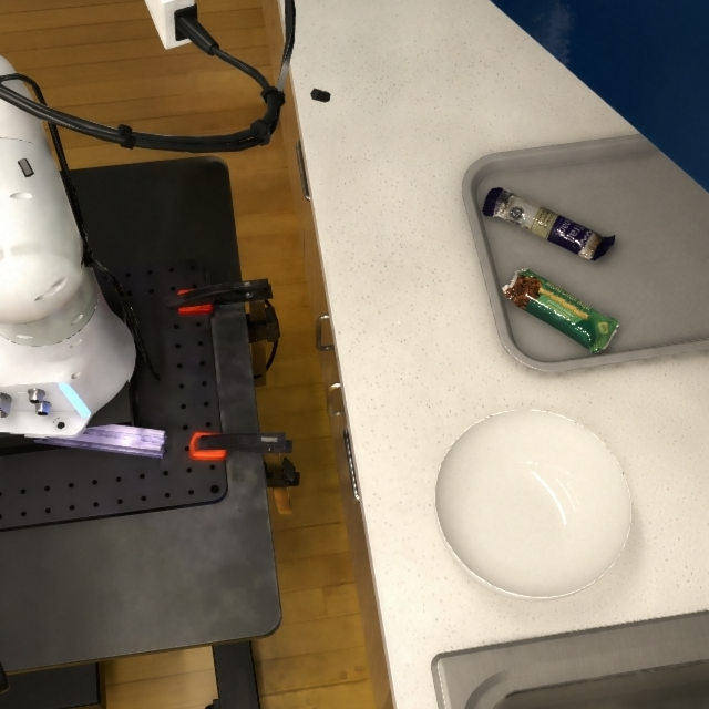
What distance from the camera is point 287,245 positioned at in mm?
2345

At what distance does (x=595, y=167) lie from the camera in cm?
141.7

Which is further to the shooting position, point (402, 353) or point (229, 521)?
point (402, 353)

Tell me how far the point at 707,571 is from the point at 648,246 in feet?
1.31

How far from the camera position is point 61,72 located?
2.53 m

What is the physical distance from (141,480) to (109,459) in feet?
0.14

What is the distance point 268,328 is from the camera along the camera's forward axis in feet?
4.51

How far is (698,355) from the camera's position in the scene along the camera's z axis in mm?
1307

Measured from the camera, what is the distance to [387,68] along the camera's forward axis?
1.48 m

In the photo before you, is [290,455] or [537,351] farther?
[290,455]

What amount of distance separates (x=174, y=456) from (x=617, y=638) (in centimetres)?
50.5

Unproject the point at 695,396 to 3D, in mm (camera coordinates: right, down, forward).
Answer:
(387, 47, 1284)

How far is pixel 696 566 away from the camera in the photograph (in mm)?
1195

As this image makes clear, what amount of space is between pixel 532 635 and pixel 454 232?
0.49m

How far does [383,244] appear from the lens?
136.1 centimetres

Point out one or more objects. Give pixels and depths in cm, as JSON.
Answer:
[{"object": "green wrapped snack bar", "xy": [571, 310], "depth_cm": 129.3}]

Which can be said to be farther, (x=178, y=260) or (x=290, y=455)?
(x=290, y=455)

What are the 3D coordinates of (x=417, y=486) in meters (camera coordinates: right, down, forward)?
(0.068, 0.144, 1.225)
